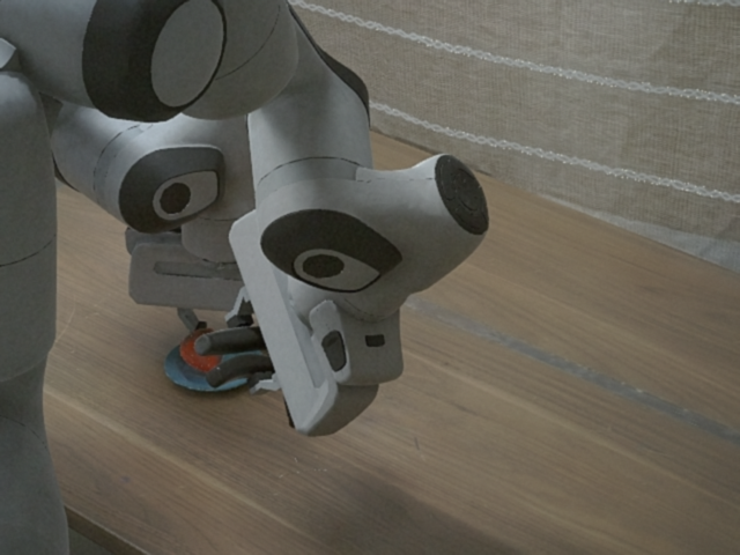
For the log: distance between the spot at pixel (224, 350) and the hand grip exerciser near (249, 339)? 0.03 m
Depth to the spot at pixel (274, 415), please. 2.02 m
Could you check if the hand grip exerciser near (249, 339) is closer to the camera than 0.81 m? nope
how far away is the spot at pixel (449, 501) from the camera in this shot 1.90 m
